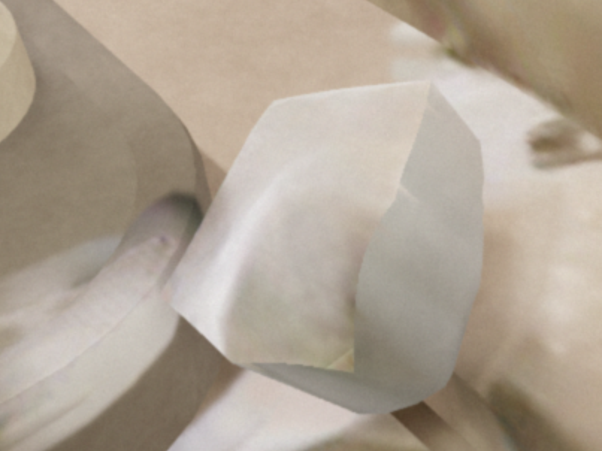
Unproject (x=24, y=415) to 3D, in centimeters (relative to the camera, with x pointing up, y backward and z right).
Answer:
(-5.0, -29.5, -7.2)

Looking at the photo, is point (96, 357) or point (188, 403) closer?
point (96, 357)

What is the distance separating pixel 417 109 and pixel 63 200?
11.6cm

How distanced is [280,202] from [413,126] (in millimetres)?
56

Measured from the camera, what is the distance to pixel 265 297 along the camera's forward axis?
0.941 ft

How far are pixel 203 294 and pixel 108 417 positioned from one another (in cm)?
4.5

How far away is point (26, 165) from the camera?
0.370 meters

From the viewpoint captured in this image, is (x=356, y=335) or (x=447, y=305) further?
(x=447, y=305)

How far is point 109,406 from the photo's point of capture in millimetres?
315

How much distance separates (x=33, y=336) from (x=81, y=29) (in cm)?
16.1

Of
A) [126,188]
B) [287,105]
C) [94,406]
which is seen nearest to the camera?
[94,406]

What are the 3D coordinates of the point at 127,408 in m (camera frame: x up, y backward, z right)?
(-0.052, -0.322, -0.049)

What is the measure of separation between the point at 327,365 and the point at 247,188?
57 mm

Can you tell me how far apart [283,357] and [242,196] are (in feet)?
0.161

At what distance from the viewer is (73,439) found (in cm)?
31.0

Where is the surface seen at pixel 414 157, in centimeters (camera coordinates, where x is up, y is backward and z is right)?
(1.9, -31.8, 3.2)

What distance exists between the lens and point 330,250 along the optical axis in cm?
28.8

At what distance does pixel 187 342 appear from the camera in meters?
0.341

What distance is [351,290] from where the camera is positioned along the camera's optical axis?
28.9cm

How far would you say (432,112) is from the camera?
0.335 metres

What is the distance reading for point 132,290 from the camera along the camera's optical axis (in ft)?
1.040

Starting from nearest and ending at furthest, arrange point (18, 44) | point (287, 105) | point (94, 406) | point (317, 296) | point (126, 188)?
1. point (317, 296)
2. point (94, 406)
3. point (287, 105)
4. point (126, 188)
5. point (18, 44)
